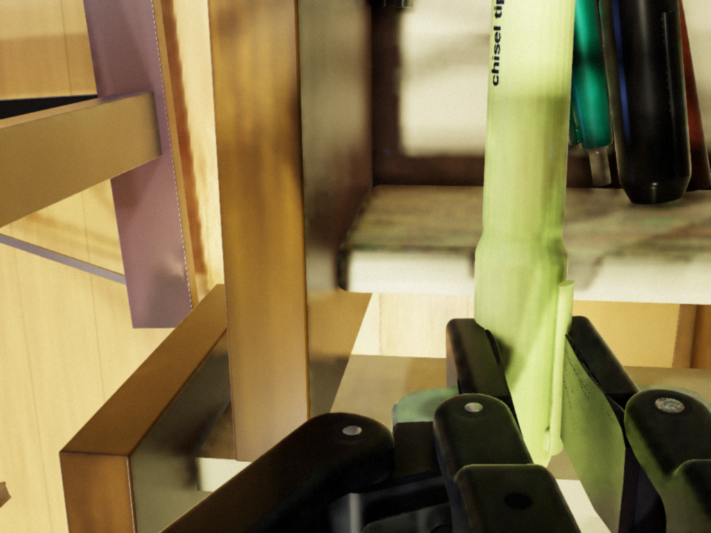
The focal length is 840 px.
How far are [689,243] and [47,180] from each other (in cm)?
78.0

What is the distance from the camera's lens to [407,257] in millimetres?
195

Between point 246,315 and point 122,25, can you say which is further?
point 122,25

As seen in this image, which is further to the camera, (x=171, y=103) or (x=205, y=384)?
(x=171, y=103)

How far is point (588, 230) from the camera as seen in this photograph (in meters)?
0.208

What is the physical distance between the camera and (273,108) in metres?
0.150

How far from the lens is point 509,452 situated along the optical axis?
11.1 centimetres

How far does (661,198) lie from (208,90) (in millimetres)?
1090

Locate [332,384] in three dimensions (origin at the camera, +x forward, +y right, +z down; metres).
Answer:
(0.195, -0.005, 0.027)

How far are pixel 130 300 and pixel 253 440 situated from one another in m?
1.123

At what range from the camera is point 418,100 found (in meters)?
0.257

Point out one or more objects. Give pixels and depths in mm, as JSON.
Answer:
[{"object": "lime highlighter", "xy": [521, 72], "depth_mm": 142}, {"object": "thick marker", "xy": [639, 88], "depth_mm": 218}]

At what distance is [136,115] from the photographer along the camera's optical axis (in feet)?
3.576

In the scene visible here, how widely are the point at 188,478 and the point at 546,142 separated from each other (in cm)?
13.2

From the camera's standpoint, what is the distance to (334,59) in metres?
0.185

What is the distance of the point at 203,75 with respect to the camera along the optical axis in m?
1.241

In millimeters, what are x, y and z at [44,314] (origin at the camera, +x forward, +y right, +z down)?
(1392, -517, 80)

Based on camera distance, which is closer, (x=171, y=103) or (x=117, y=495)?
(x=117, y=495)
